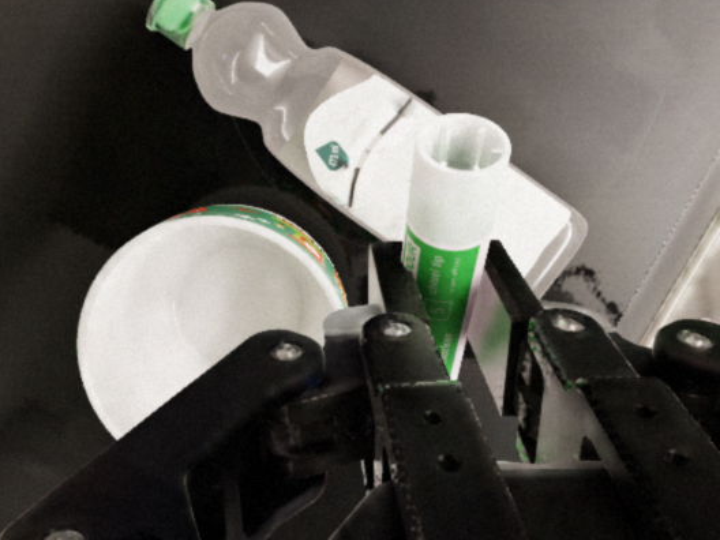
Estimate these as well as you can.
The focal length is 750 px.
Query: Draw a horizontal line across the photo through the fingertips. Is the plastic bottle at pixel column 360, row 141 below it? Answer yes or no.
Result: No.
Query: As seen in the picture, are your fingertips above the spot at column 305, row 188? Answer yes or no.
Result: No.
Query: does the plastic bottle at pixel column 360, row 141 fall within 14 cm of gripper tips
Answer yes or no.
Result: No.
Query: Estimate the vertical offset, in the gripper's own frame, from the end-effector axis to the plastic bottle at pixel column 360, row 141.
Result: Down 1.6 cm.
